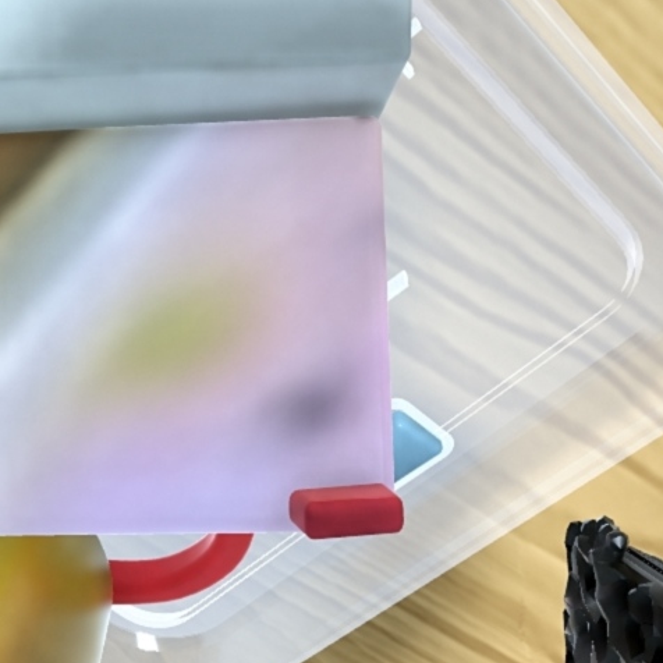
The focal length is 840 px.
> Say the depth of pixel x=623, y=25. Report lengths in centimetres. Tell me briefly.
About 15.4cm.
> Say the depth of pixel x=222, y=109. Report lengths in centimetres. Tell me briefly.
About 8.4cm.
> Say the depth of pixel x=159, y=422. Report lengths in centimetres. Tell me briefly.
About 8.3cm.
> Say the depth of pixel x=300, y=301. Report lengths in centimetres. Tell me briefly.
About 8.4cm.
